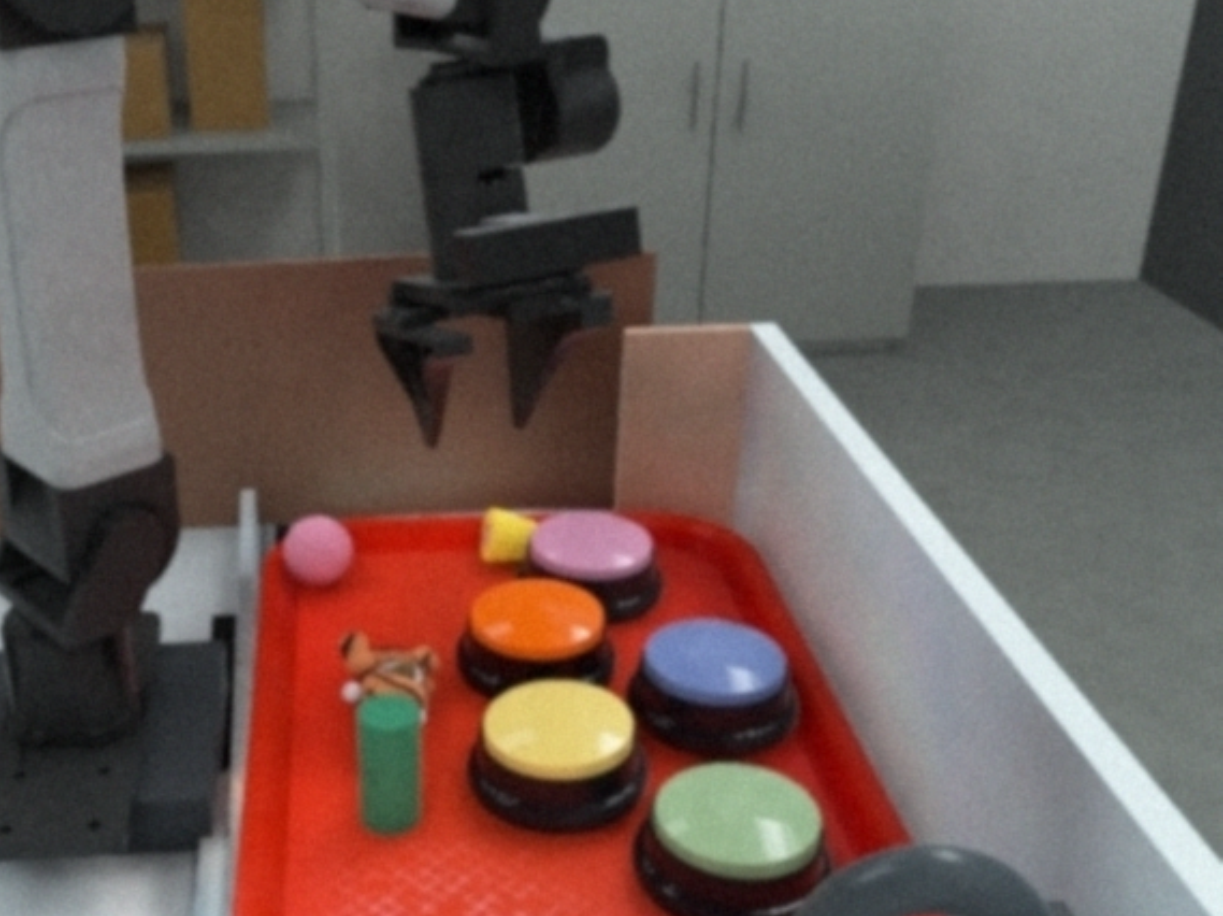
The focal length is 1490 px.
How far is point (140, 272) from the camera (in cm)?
93.6
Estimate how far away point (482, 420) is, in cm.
100.2
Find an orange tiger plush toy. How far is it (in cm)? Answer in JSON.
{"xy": [422, 661], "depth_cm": 77.6}
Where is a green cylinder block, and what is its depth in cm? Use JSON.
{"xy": [394, 732], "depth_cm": 66.2}
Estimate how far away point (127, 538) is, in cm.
69.3
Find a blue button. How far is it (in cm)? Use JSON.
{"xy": [693, 682], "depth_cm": 73.5}
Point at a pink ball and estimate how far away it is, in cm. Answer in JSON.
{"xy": [310, 553], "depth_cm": 87.4}
